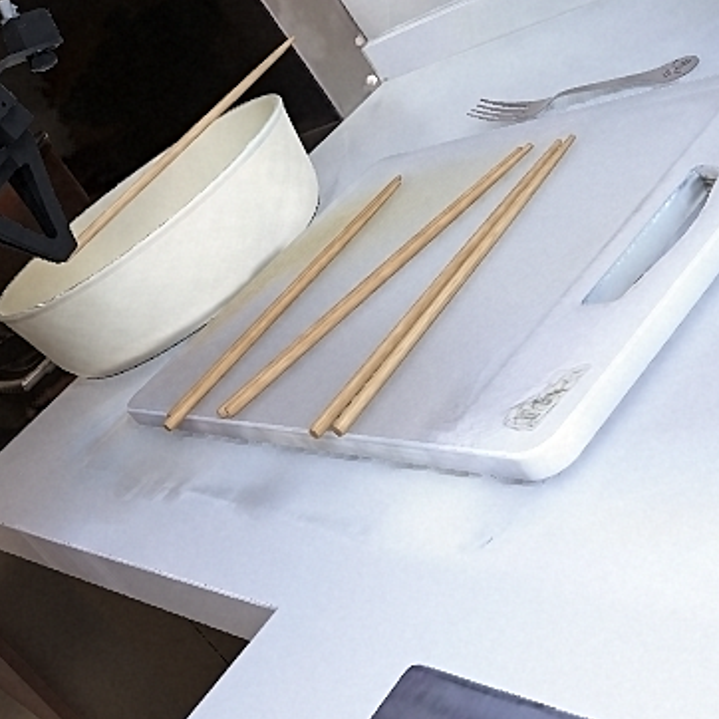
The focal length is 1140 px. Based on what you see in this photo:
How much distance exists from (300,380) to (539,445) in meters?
0.206

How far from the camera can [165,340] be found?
2.723 ft

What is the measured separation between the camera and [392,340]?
0.567m

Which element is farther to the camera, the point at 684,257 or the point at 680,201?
the point at 680,201

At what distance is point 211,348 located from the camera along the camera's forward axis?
29.00 inches

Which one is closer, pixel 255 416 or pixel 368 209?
pixel 255 416

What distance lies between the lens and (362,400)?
1.748 ft

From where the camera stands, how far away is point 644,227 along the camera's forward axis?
0.517 m

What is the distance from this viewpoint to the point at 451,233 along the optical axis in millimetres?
648

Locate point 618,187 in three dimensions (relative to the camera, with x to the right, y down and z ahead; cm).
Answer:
(12.7, -8.4, 56.5)

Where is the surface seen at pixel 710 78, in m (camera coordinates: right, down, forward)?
(0.184, -0.148, 0.607)

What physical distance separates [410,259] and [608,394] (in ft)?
0.767

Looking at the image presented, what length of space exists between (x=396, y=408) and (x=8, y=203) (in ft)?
2.110

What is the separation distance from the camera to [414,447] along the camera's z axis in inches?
19.02

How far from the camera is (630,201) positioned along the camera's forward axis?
21.45 inches

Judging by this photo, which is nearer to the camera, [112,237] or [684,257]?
[684,257]

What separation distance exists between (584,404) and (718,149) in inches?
6.79
